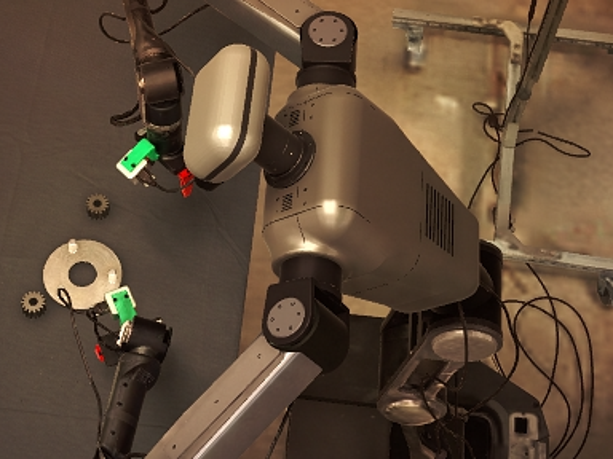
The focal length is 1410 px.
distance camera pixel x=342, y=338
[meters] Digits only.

1.95

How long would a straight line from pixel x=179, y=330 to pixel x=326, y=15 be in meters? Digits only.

0.62

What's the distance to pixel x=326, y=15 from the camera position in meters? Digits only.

2.17

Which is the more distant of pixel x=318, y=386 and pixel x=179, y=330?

pixel x=318, y=386

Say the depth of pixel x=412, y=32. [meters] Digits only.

3.83

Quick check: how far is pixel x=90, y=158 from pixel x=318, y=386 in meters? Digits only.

0.78

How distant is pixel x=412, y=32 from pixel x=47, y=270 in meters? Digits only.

1.67

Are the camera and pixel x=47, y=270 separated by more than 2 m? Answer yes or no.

yes

